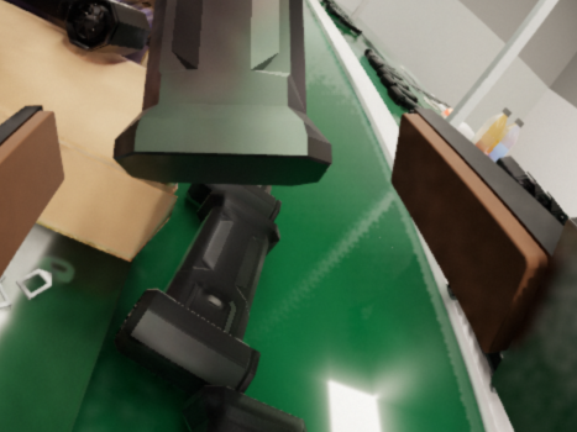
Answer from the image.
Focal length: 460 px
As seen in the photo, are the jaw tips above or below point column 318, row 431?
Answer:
Above
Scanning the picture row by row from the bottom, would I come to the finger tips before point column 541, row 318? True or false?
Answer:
False
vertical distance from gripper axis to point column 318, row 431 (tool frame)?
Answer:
8.8 in down
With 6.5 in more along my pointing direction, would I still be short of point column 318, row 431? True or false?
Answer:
False
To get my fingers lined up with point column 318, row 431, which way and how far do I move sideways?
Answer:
2.1 in right
